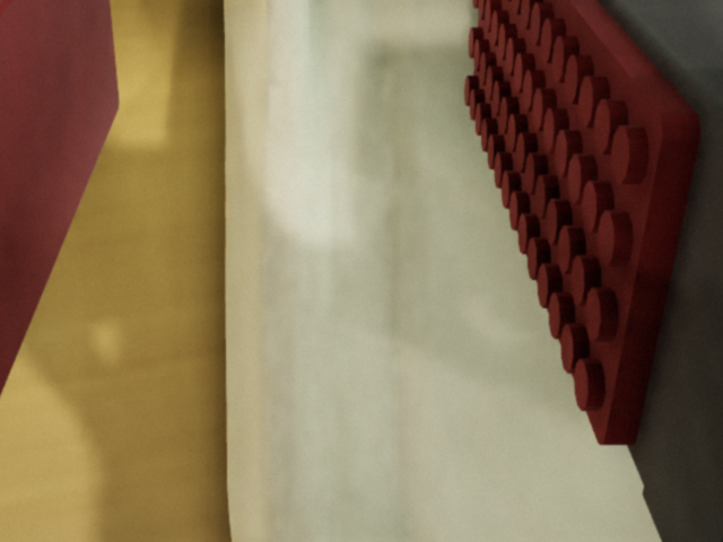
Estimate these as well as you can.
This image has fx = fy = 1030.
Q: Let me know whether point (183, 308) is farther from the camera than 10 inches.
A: No
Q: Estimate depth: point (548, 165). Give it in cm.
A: It's roughly 7.6 centimeters from the lens.
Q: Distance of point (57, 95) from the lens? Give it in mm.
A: Its depth is about 80 millimeters.
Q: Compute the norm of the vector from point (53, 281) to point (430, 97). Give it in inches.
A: Best guess: 2.5 inches.
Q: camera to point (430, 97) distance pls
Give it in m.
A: 0.138 meters from the camera.
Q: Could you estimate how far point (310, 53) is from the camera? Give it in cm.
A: Estimated at 13.3 centimeters.
